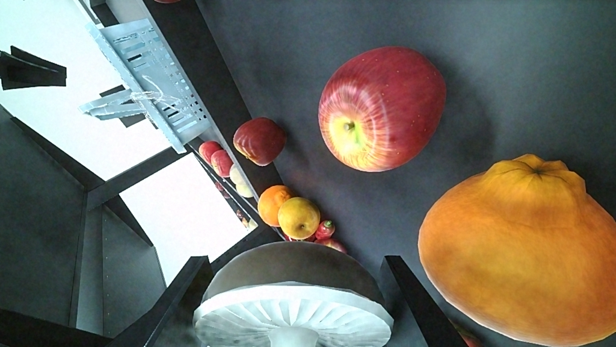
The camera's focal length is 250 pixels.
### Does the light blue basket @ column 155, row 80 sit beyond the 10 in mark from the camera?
yes

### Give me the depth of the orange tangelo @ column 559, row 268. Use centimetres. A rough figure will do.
Looks like 11 cm.

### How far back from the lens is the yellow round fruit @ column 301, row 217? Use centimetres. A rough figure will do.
About 48 cm.

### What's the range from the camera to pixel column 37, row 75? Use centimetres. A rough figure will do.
It's about 40 cm away.

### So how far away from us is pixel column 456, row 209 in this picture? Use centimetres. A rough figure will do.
I'd say 14 cm.

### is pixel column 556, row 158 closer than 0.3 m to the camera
yes

